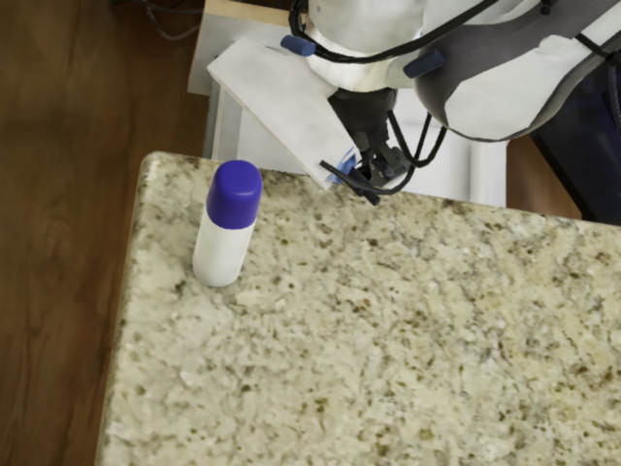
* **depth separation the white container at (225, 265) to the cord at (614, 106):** 29.0 cm
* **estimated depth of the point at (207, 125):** 140.7 cm
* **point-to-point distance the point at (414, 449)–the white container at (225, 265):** 18.7 cm
